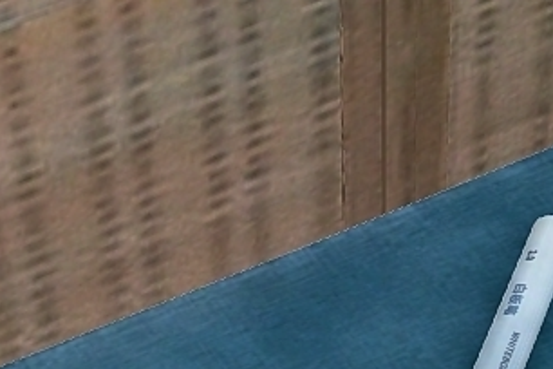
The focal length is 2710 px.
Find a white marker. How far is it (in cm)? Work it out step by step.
Location: (519, 317)
Edges: (491, 325), (534, 343)
Size in the image = √((534 - 491)² + (343 - 325)²) = 47 px
Actual size ≈ 1.5 cm
Distance = focal length × actual size / size in the image = 2710 × 1.5 / 47 = 86.5 cm
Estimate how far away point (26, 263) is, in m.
1.412
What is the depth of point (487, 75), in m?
1.471
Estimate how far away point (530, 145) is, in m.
1.526
